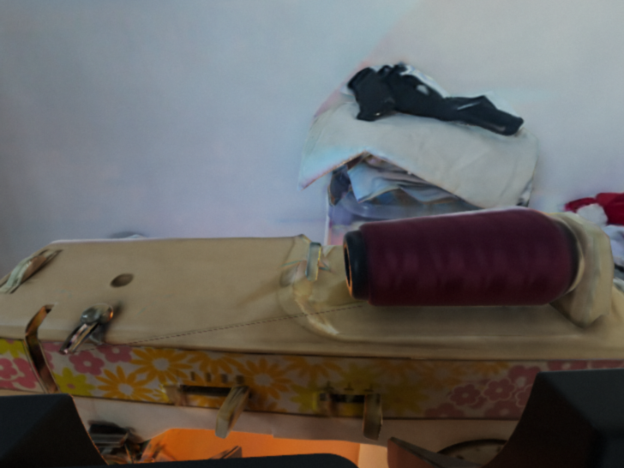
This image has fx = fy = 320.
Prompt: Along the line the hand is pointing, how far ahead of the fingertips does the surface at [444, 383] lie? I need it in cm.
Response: ~1.9 cm

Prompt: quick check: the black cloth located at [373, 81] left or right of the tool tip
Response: Right

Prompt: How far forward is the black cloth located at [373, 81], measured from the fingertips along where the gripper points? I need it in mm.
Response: ~336 mm

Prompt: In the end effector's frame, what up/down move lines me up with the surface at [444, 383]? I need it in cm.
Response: Up 1.3 cm

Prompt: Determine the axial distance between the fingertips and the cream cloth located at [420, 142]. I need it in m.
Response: ~0.224 m

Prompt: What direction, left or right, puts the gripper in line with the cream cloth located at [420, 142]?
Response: Right

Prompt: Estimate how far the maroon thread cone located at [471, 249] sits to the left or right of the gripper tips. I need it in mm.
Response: Right 76 mm

